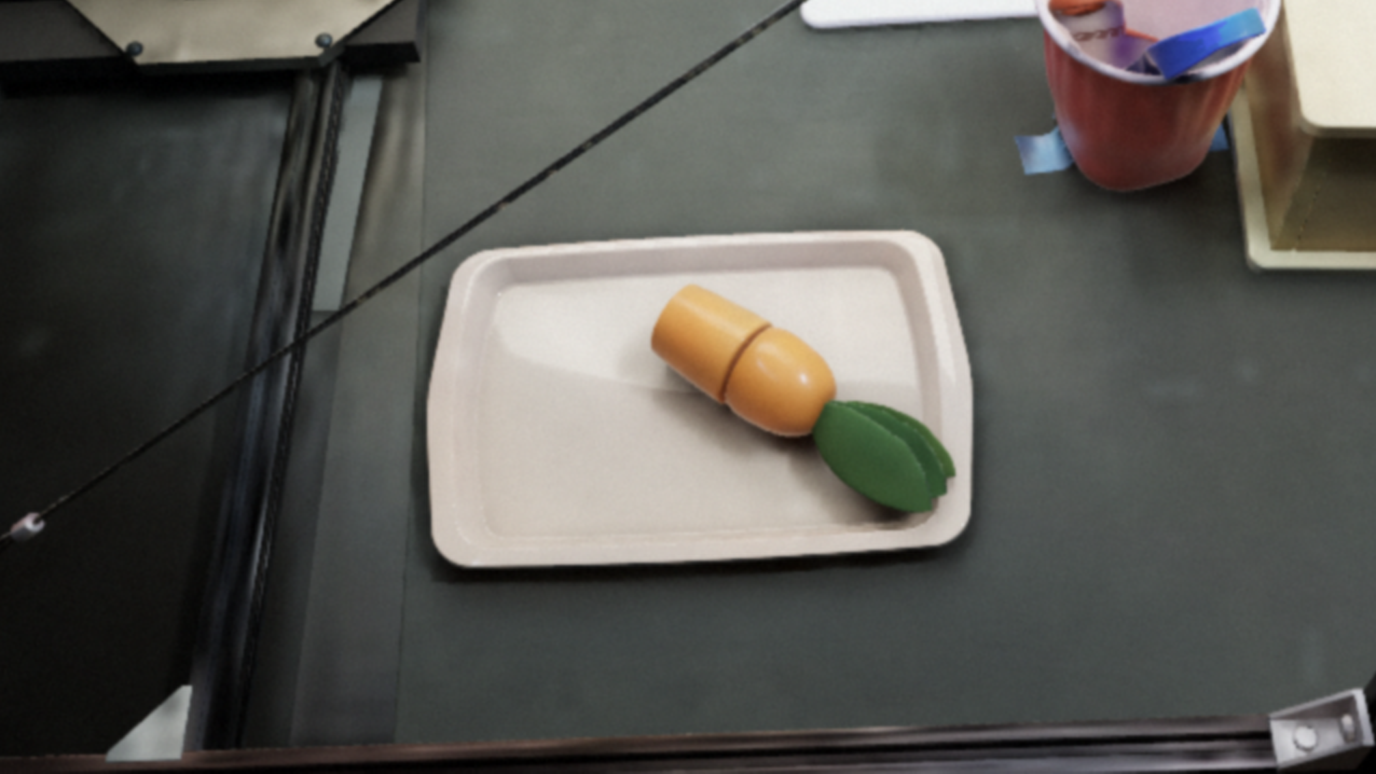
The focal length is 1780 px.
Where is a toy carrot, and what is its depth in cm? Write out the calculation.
Position in the image: (881, 436)
Endpoints: (739, 357), (944, 493)
Size in the image = sqrt((944 - 739)**2 + (493 - 357)**2) = 246 px
True size ~ 9.8 cm
Distance from the camera = focal length * true size / size in the image = 1780 * 9.8 / 246 = 70.9 cm
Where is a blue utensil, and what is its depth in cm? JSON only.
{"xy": [1165, 57], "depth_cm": 68.6}
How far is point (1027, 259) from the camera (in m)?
0.793
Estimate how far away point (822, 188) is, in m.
0.820
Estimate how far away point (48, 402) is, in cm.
77.5
